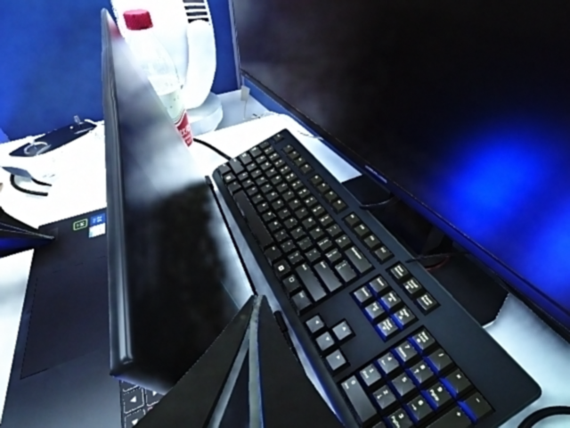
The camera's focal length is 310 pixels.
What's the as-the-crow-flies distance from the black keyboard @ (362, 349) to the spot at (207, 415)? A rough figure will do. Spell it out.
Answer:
Twenty-six centimetres
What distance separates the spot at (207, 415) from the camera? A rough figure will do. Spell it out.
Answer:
Six centimetres
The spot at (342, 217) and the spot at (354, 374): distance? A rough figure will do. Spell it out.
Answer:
Seventeen centimetres
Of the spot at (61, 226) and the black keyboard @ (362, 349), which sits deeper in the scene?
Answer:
The spot at (61, 226)
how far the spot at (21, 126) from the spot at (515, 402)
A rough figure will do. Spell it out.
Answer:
Ninety-six centimetres
